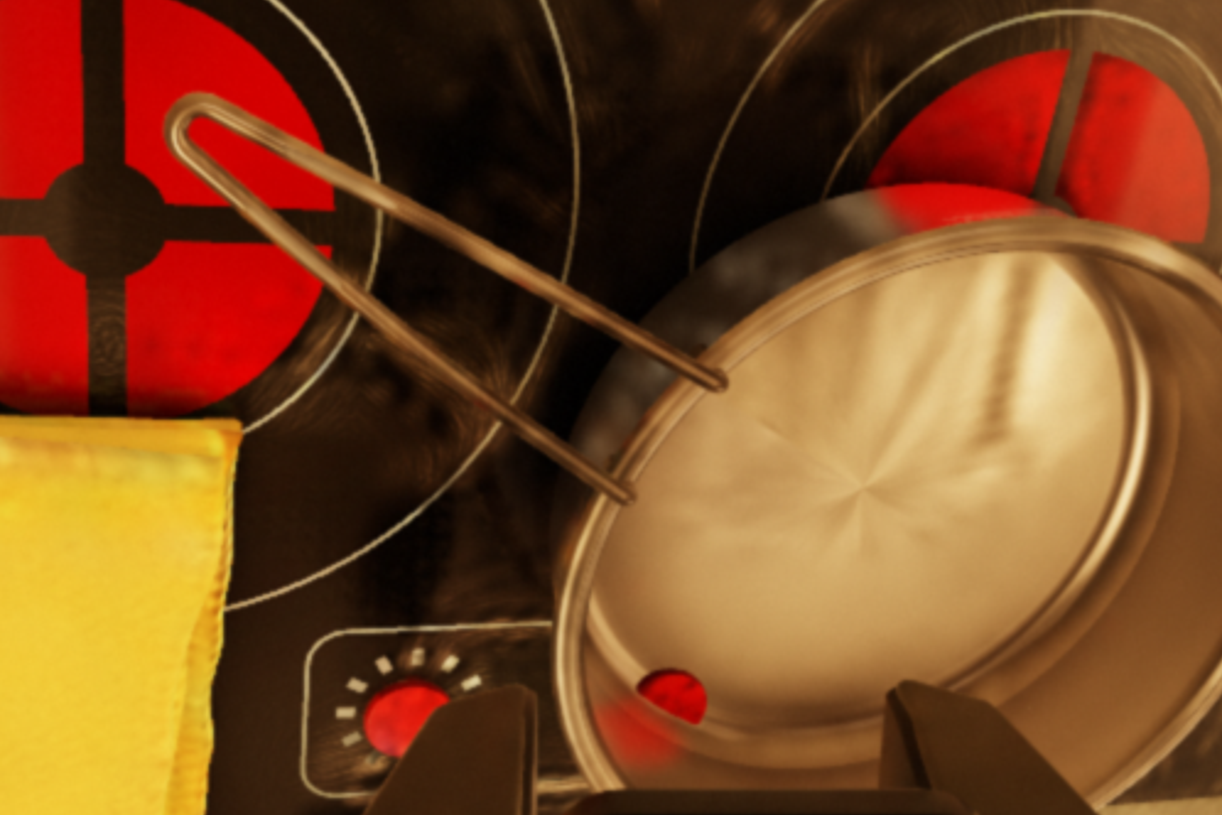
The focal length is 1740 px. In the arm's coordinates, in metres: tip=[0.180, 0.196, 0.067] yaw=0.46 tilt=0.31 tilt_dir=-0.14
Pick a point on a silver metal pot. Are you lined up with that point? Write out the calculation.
Silver metal pot: pixel (963, 531)
Where the gripper would land: (593, 517)
Offset right in the image ≈ 0.054 m
Offset up in the image ≈ -0.011 m
Image right, in the arm's axes = (cos(yaw), sin(yaw)) = (cos(0.46), sin(0.46)) = (0.896, 0.444)
Image up, in the arm's axes = (-sin(yaw), cos(yaw)) = (-0.444, 0.896)
Move = offset right × image right + offset up × image up = 0.054 × (0.896, 0.444) + (-0.011) × (-0.444, 0.896) = (0.053, 0.014) m
Goal = tip + move = (0.180, 0.196) + (0.053, 0.014) = (0.233, 0.210) m
Distance to move = √(0.053² + 0.014²) = 0.055 m
Lined up (within 0.02 m)? 0.055 ≥ 0.02, so no
